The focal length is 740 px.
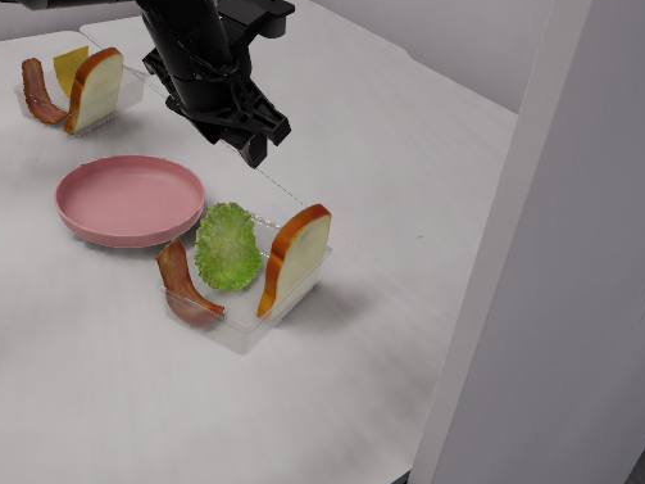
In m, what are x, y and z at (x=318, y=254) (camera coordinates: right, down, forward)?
(-0.005, 0.016, 0.923)

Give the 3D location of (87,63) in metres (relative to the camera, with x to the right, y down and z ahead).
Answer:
(-0.363, -0.276, 1.137)

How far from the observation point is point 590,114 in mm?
527

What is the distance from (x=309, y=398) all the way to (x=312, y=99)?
2.452 ft

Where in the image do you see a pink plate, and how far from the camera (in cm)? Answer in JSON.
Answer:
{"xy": [122, 182], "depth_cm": 110.3}

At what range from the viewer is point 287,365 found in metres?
0.852

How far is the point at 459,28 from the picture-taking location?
1.556m

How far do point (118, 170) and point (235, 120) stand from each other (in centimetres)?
52.9

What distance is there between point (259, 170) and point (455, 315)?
1.358ft

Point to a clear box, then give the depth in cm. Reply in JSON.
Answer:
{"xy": [104, 107], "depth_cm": 122.7}

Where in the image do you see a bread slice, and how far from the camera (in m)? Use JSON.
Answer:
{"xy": [298, 257], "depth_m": 0.870}

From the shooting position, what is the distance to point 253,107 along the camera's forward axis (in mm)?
613

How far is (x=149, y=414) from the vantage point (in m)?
0.773

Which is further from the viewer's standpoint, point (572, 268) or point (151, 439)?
point (151, 439)

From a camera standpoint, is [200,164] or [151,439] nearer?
[151,439]

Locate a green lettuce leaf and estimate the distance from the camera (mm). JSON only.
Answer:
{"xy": [235, 254], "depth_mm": 968}

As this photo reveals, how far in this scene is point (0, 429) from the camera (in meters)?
0.735

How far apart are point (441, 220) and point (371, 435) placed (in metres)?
0.442

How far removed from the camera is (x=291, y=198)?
113.2 cm

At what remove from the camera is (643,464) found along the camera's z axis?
175.5 cm

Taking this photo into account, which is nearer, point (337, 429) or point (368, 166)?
point (337, 429)
